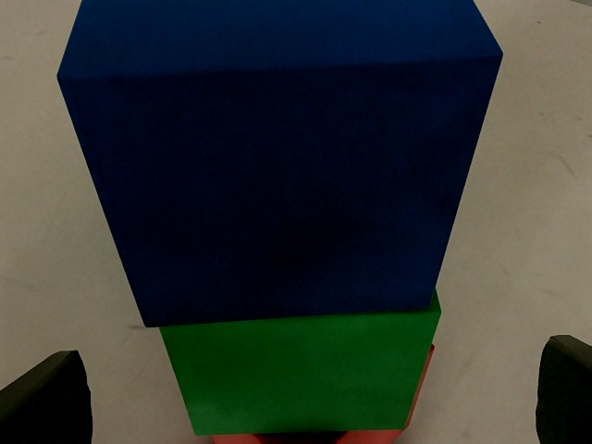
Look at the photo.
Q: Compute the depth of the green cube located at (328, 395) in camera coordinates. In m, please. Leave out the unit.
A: 0.124
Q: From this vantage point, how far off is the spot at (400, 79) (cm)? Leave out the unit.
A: 6.7
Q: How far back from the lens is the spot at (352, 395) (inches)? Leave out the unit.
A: 4.9
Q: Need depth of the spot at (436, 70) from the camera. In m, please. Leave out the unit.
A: 0.066
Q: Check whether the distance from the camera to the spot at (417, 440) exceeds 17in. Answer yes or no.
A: no
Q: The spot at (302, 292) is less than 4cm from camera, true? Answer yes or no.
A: no
